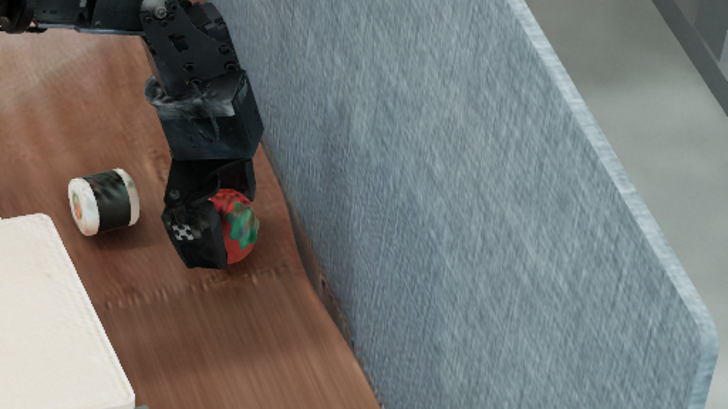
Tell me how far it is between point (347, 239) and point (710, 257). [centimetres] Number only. 124
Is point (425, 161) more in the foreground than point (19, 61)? yes
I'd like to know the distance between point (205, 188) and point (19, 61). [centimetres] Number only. 25
